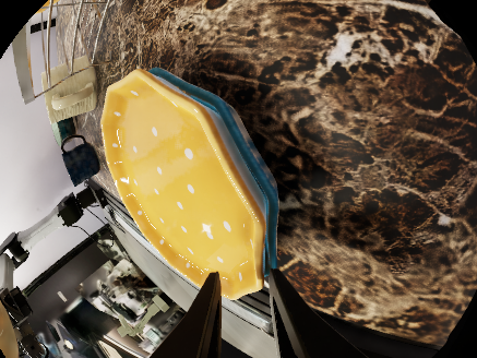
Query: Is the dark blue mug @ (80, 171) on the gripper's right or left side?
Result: left
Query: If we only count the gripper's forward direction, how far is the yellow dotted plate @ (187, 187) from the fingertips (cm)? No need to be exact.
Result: 5
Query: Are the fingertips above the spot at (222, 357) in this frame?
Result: yes
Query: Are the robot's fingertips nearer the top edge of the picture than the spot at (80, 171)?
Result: no
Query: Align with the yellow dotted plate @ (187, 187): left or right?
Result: left
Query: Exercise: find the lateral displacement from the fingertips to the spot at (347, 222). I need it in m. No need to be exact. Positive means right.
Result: 0.06
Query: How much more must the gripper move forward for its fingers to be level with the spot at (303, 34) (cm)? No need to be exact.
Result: 3
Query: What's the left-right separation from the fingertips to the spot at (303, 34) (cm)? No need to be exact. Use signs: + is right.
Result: 3
